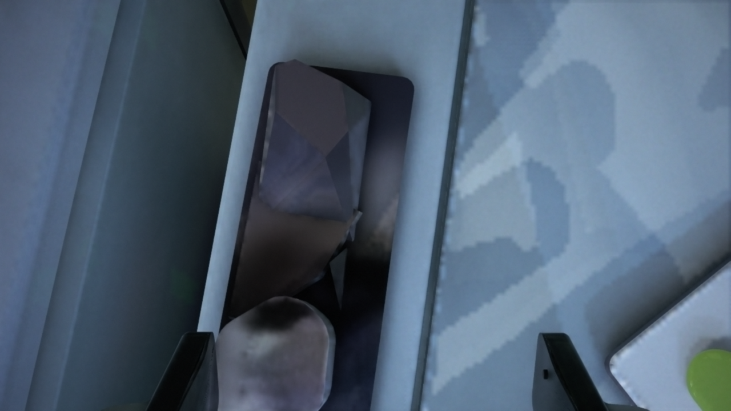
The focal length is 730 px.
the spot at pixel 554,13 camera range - 29.6 centimeters
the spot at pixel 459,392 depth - 27.1 centimeters
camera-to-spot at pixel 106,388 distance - 35.8 centimeters
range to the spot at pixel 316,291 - 26.8 centimeters
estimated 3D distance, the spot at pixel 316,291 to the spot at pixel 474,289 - 6.0 centimeters
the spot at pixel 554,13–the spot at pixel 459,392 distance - 15.5 centimeters
